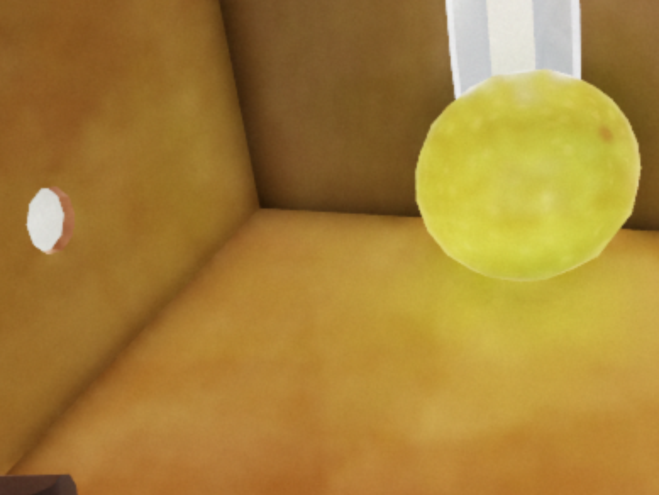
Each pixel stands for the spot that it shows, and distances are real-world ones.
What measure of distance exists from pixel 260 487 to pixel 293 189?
128mm

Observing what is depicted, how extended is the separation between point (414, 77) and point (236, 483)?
0.426 feet

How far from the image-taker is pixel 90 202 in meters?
0.19

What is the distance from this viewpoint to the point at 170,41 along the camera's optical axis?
217 millimetres

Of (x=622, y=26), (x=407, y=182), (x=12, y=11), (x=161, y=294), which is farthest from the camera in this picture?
(x=407, y=182)

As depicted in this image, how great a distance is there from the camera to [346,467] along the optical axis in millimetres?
161

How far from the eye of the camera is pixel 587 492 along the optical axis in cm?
14.7

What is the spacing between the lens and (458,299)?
209 millimetres

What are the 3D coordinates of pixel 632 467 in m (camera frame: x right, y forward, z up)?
(0.060, 0.151, -0.043)

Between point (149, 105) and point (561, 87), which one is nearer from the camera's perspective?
point (561, 87)

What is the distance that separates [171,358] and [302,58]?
102 mm

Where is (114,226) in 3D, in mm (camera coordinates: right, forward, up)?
(-57, 200, 6)

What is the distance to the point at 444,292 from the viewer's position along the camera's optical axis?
0.21 m

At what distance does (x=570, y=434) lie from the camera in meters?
0.16

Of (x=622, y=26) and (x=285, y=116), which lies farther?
(x=285, y=116)

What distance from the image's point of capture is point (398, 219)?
254 mm

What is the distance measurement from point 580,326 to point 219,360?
0.304ft
